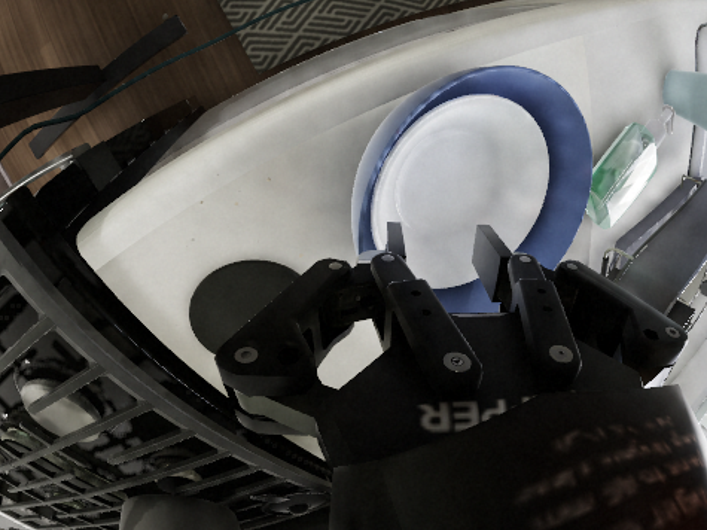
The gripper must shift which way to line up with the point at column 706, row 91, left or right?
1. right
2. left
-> 1
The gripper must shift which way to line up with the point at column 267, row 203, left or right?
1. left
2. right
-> 1
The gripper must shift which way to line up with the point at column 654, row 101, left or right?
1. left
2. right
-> 2
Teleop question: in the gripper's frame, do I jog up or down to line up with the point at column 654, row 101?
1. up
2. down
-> 1
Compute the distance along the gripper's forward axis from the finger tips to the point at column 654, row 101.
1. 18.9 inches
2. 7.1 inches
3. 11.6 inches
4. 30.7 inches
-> 2
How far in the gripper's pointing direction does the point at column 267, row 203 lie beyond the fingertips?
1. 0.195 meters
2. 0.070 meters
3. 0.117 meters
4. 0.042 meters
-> 4
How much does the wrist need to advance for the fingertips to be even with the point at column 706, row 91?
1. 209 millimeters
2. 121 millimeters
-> 2
